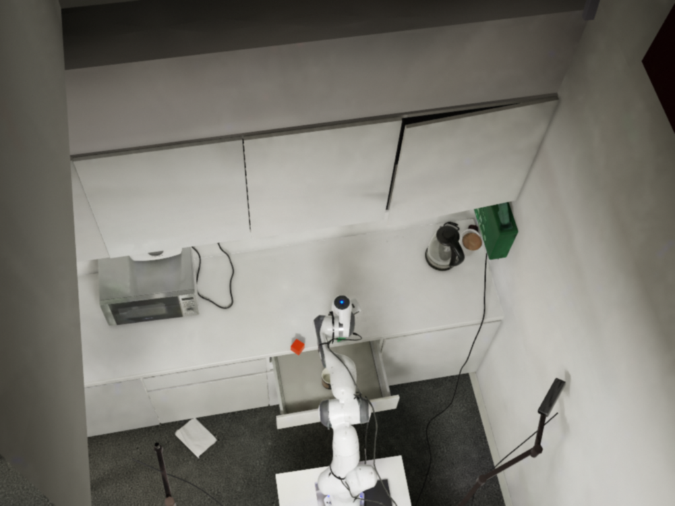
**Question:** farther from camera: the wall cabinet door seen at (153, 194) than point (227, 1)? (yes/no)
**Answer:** Yes.

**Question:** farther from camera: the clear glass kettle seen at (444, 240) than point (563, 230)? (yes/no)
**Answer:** Yes.

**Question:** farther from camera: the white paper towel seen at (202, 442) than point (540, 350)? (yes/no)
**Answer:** Yes.

